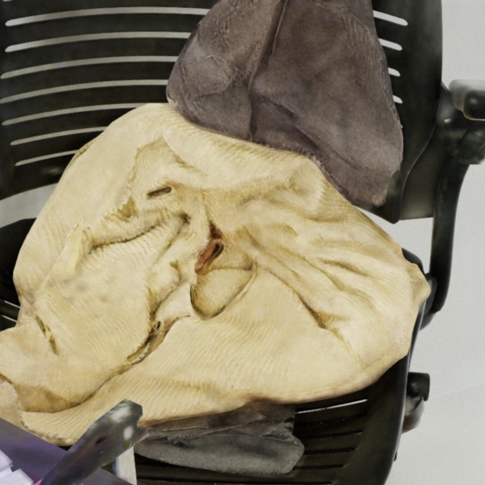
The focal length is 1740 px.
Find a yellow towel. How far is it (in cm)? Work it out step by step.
Location: (213, 250)
Opposite edges: (24, 241), (380, 376)
Span in the image = sqrt((380 - 24)^2 + (376 - 241)^2) = 381 px
Actual span ≈ 39.2 cm
Distance = focal length * actual span / span in the image = 1740 * 39.2 / 381 = 179.0 cm
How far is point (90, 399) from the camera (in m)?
1.659
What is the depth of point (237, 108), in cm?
171.4
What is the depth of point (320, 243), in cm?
170.8
